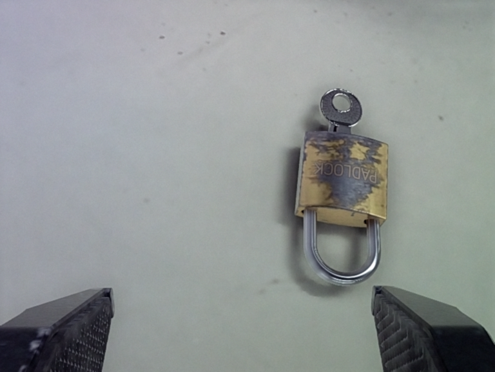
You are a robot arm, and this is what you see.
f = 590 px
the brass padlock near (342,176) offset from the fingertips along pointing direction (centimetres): 6
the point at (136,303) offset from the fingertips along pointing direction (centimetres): 4
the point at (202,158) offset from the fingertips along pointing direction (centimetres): 7
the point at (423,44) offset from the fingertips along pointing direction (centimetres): 11
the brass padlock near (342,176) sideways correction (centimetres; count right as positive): 3
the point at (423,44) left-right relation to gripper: right
